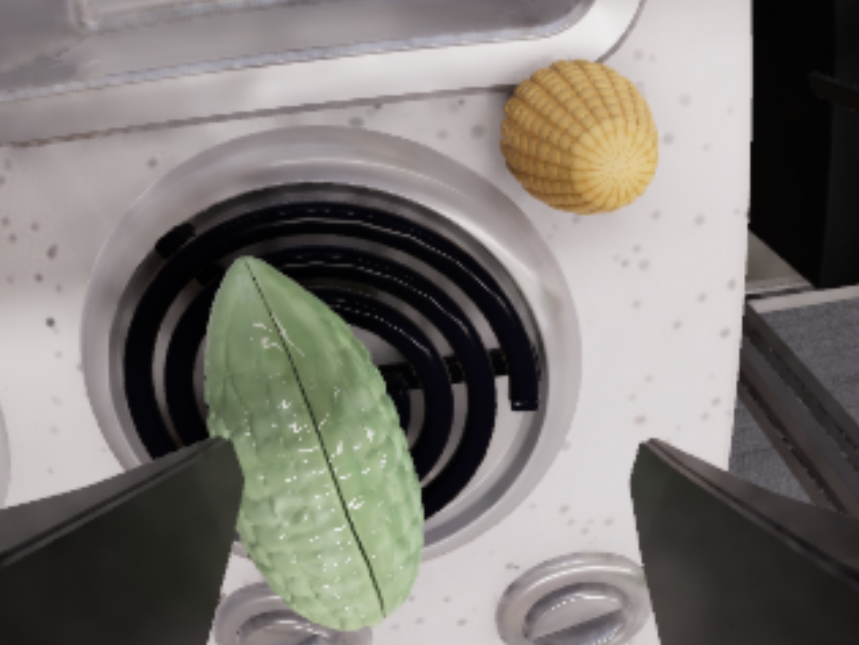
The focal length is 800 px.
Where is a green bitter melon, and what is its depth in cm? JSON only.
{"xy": [316, 461], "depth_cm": 14.8}
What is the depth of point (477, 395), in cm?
18.7
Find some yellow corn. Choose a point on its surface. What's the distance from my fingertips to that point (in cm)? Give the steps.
Where the fingertips would meet: pixel (434, 462), depth ≈ 11.8 cm
Yellow corn: pixel (602, 131), depth ≈ 15.2 cm
Ahead = object depth - fingertip depth = 15.2 - 11.8 = 3.4 cm
Right of the fingertips ≈ 3.1 cm
Down from the fingertips ≈ -5.4 cm
Distance = √(ahead² + right² + down²) = √(3.4² + 3.1² + (-5.4)²) = 7.1 cm
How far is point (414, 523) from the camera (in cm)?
16.5
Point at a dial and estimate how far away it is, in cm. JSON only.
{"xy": [607, 610], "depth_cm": 22.6}
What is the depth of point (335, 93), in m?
0.177
